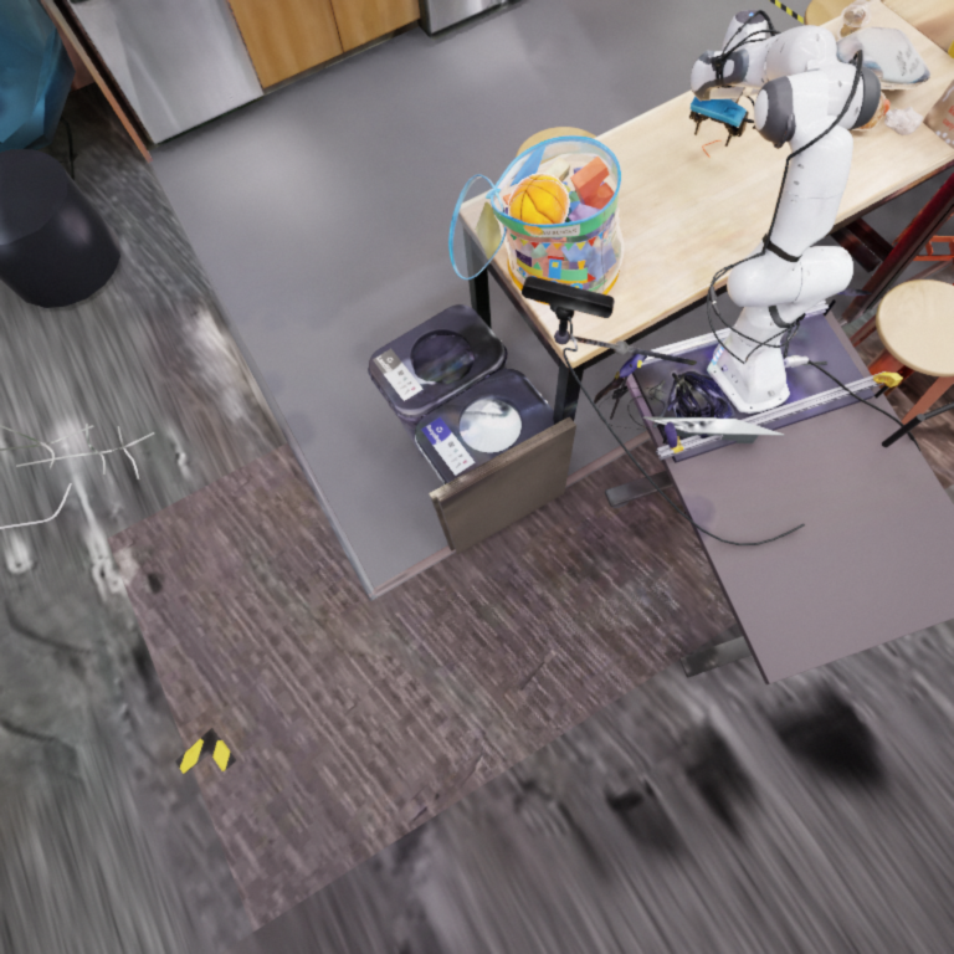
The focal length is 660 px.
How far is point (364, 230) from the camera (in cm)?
307.1
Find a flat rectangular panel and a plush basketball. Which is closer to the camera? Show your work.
Flat rectangular panel: at (491, 491), depth: about 207.8 cm
Plush basketball: at (553, 203), depth: about 142.7 cm
Compare the depths: 142.7 < 207.8
Closer: plush basketball
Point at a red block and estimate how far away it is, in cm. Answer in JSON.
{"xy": [594, 169], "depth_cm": 145.4}
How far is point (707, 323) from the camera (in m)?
2.773
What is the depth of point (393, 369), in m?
2.184
